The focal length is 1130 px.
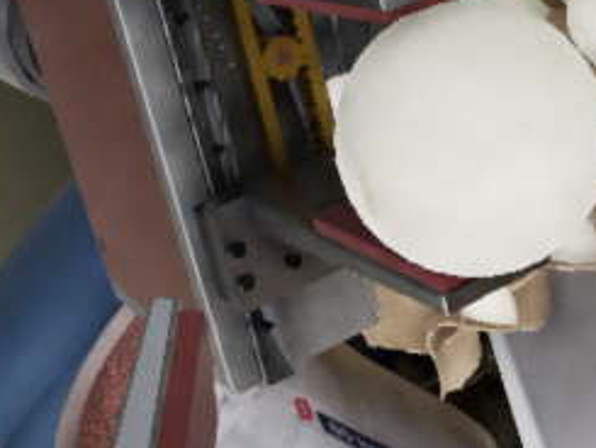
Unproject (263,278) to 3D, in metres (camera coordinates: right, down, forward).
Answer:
(-0.007, 0.012, 0.250)

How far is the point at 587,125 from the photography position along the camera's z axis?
0.500 ft

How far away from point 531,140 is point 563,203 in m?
0.011

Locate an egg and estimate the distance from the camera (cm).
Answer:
[480, 98], 14.7 cm

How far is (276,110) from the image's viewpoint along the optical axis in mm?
258

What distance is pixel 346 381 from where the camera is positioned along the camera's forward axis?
1649 millimetres

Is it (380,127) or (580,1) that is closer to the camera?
(380,127)

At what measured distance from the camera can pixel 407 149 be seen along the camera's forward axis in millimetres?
150

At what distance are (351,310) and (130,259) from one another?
0.212 ft

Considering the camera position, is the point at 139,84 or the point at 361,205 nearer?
the point at 361,205

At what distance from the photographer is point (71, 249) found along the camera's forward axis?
2.067 meters

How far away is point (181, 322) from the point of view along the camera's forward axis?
13.3 cm

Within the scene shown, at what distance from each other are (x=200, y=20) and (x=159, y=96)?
0.019 meters

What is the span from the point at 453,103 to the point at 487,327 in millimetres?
364

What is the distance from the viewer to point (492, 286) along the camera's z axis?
18.5 cm

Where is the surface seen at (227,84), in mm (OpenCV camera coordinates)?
(-16, -31, 250)

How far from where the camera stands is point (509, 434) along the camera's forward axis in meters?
2.061

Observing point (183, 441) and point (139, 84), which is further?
point (139, 84)
